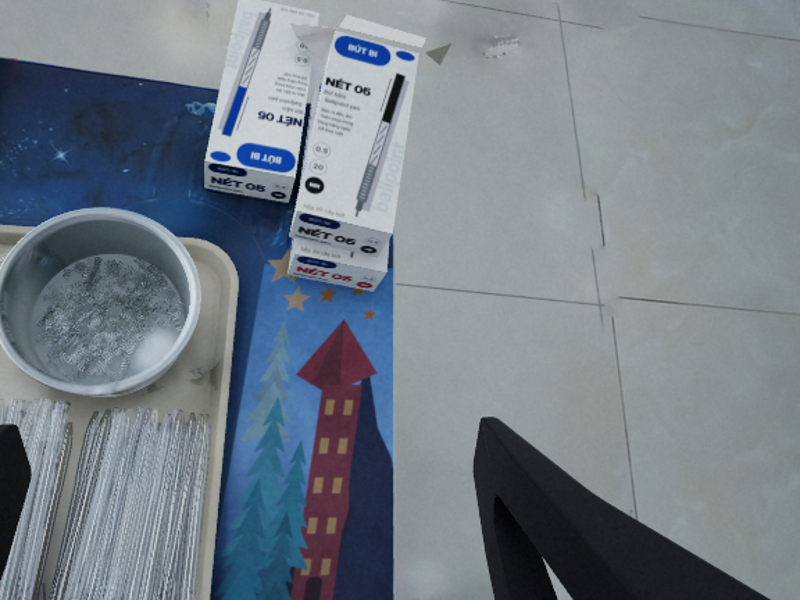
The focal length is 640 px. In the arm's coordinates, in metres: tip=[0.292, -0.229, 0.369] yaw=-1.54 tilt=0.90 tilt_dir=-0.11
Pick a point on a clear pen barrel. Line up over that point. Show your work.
Clear pen barrel: pixel (172, 563)
Going straight down, the gripper lands at: (215, 506)
Error right in the picture ≈ -0.022 m
Error up in the picture ≈ -0.030 m
Picture right, in the arm's axes = (cos(yaw), sin(yaw)) = (cos(-1.54), sin(-1.54)) = (0.031, -1.000)
Picture up, in the arm's axes = (-sin(yaw), cos(yaw)) = (1.000, 0.031)
Move = error right × picture right + error up × picture up = -0.022 × (0.031, -1.000) + (-0.030) × (1.000, 0.031) = (-0.031, 0.021) m
New position = tip + move = (0.292, -0.229) + (-0.031, 0.021) = (0.261, -0.208) m
Distance to move = √((-0.031)² + 0.021²) = 0.037 m
Lined up before the move (within 0.02 m)? 0.037 ≥ 0.02, so no
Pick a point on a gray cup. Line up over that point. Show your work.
Gray cup: pixel (14, 335)
Going straight down, the gripper lands at: (215, 506)
Error right in the picture ≈ -0.119 m
Error up in the picture ≈ 0.091 m
Picture right, in the arm's axes = (cos(yaw), sin(yaw)) = (cos(-1.54), sin(-1.54)) = (0.031, -1.000)
Picture up, in the arm's axes = (-sin(yaw), cos(yaw)) = (1.000, 0.031)
Move = error right × picture right + error up × picture up = -0.119 × (0.031, -1.000) + 0.091 × (1.000, 0.031) = (0.087, 0.122) m
New position = tip + move = (0.292, -0.229) + (0.087, 0.122) = (0.379, -0.107) m
Distance to move = √(0.087² + 0.122²) = 0.150 m
Lined up before the move (within 0.02 m)? 0.150 ≥ 0.02, so no
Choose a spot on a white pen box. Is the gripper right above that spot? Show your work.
White pen box: pixel (261, 85)
Going straight down, the gripper lands at: (215, 506)
Error right in the picture ≈ 0.016 m
Error up in the picture ≈ 0.296 m
Picture right, in the arm's axes = (cos(yaw), sin(yaw)) = (cos(-1.54), sin(-1.54)) = (0.031, -1.000)
Picture up, in the arm's axes = (-sin(yaw), cos(yaw)) = (1.000, 0.031)
Move = error right × picture right + error up × picture up = 0.016 × (0.031, -1.000) + 0.296 × (1.000, 0.031) = (0.296, -0.007) m
New position = tip + move = (0.292, -0.229) + (0.296, -0.007) = (0.588, -0.236) m
Distance to move = √(0.296² + (-0.007)²) = 0.296 m
Lined up (within 0.02 m)? 0.296 ≥ 0.02, so no
